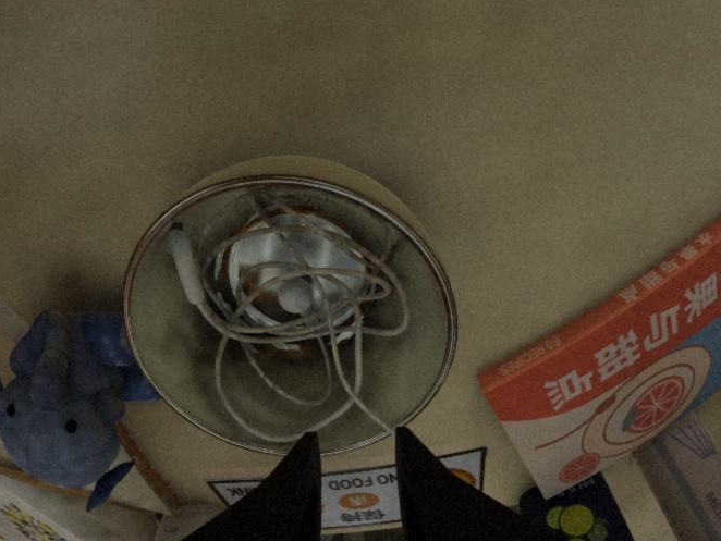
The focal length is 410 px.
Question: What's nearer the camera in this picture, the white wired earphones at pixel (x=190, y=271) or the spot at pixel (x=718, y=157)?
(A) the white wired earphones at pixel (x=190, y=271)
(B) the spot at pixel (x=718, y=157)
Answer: A

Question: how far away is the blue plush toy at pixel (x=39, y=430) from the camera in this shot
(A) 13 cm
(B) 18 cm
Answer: A

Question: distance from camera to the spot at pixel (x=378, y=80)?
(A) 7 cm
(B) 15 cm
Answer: B

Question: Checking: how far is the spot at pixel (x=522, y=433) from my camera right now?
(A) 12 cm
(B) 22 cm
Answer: B

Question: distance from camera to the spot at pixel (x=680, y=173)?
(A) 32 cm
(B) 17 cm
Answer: B

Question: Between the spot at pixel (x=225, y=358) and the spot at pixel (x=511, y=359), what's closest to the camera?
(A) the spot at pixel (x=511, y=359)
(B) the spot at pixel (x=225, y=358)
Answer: B

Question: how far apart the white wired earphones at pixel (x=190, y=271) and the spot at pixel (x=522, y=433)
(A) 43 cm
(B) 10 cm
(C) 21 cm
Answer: C

